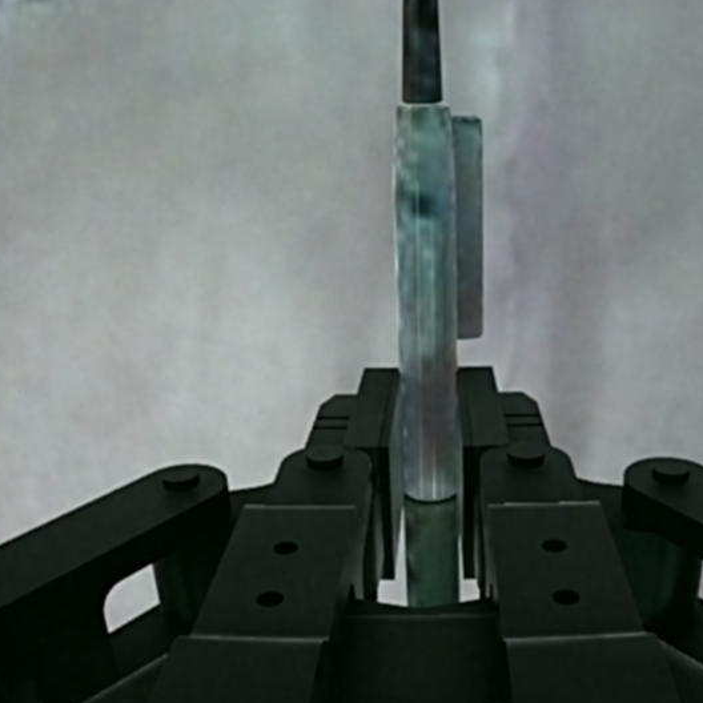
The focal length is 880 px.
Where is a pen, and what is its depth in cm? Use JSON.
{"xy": [428, 334], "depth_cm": 14.5}
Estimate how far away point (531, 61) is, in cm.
18.6
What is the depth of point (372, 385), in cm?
14.5
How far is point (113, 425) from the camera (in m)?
0.21
